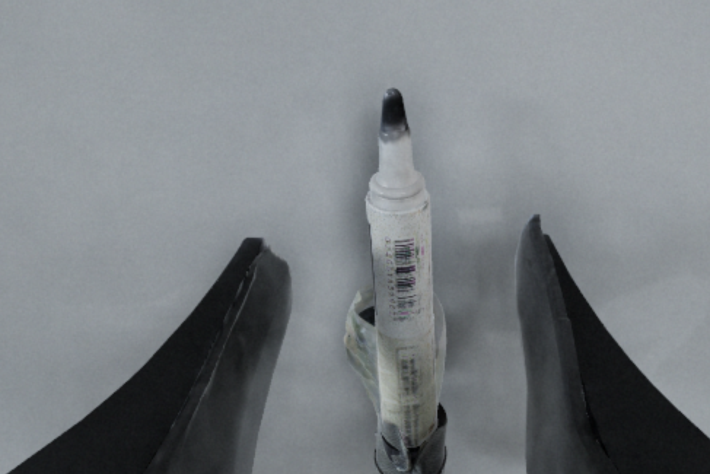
(1) depth from camera for the spot at pixel (175, 296)
A rough figure will do.
Solution: 17 cm
(2) Tell me whether the spot at pixel (175, 296) sits left of the fingers.
Solution: yes
